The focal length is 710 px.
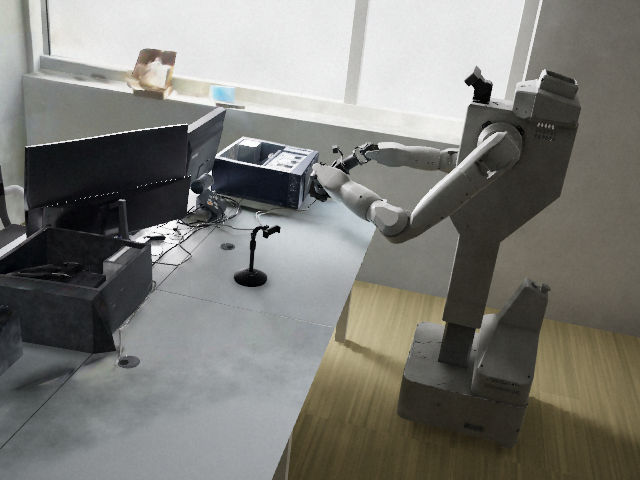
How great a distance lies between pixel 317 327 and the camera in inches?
86.14

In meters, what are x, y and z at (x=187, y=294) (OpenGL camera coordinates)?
(-0.427, -0.176, -2.290)

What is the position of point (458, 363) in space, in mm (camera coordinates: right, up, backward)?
(576, -514, -2958)

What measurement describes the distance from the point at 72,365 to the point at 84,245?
1.551 ft

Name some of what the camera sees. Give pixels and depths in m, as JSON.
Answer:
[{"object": "carton", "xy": [156, 86], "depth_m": 4.053}, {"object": "black slim monitor", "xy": [111, 198], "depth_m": 2.371}, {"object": "black phone holder", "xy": [244, 274], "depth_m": 2.394}]

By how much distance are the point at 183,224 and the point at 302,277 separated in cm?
58.9

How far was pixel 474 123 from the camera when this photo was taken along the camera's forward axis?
2537 millimetres

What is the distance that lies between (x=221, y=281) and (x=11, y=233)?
55.77 inches

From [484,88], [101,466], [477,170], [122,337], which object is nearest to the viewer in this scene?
[101,466]

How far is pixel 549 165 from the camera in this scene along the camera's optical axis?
8.277 ft

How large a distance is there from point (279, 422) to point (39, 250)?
3.246ft

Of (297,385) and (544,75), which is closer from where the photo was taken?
(297,385)

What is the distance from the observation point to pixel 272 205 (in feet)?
10.02

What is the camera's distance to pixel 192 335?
81.78 inches

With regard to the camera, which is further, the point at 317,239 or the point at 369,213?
the point at 317,239

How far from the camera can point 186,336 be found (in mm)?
2069

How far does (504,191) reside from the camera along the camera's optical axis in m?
2.60

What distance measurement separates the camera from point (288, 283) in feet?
7.97
